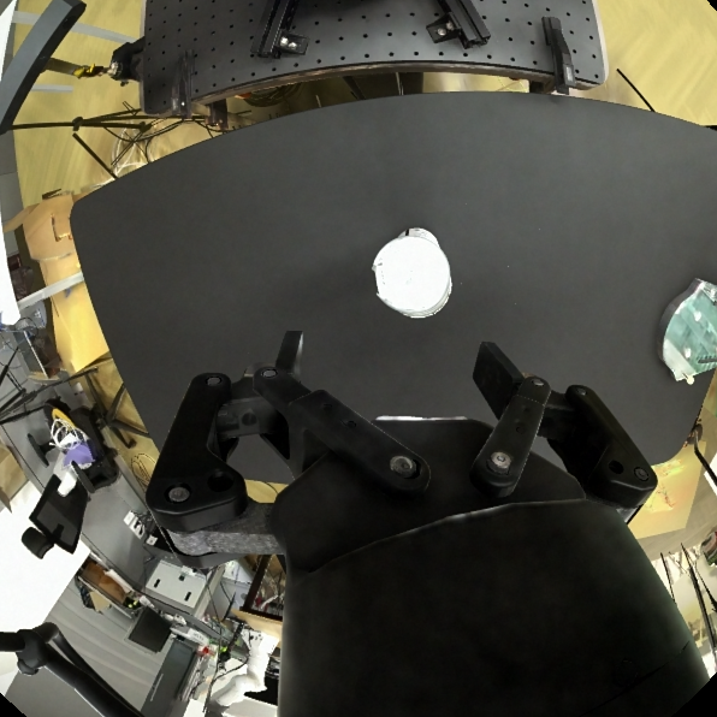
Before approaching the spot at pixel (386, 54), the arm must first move 3.5cm to the right and 25.4cm up.
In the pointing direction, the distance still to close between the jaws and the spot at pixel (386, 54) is 27.1cm.
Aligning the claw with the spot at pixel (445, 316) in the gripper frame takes 12.7cm to the right and 9.7cm down.
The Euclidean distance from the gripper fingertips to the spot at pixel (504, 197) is 33.2cm.
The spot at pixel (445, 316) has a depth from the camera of 47.0cm.
